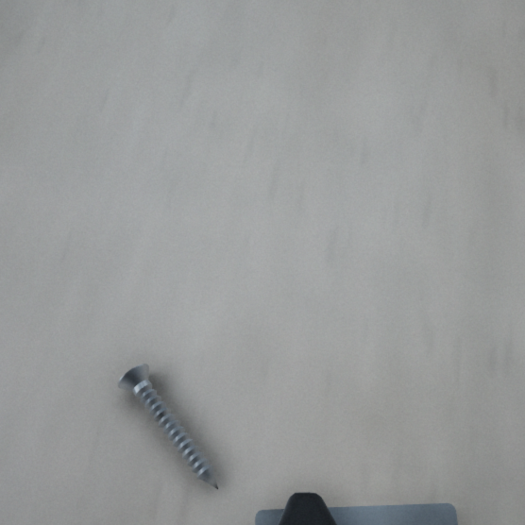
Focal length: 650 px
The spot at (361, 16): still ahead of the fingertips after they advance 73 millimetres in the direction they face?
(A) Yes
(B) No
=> A
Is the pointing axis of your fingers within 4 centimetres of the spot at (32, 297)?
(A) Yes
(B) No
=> B
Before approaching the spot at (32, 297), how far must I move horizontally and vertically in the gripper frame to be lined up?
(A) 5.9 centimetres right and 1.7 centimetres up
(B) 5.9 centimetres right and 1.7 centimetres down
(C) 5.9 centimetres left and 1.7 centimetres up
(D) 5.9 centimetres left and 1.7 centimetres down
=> C
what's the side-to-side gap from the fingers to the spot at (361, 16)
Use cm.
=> 1.8 centimetres right
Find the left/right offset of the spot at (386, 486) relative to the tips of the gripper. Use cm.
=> 1.6 centimetres right
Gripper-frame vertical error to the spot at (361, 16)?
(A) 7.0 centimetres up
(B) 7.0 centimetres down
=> A
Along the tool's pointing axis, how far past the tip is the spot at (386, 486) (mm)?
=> 17 millimetres
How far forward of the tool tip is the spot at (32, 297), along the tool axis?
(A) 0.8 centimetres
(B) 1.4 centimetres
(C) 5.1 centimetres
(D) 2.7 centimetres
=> C
